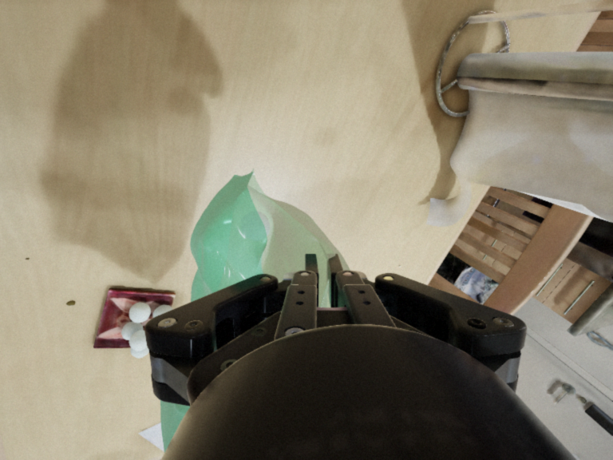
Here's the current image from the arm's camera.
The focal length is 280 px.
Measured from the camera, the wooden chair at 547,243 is 24 in away.
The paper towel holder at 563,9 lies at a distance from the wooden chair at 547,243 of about 20 in.
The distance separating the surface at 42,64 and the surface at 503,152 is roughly 19 in.
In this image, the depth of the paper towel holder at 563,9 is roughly 10 in.
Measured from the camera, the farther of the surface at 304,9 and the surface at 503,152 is the surface at 503,152.
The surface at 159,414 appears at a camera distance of 20 in.
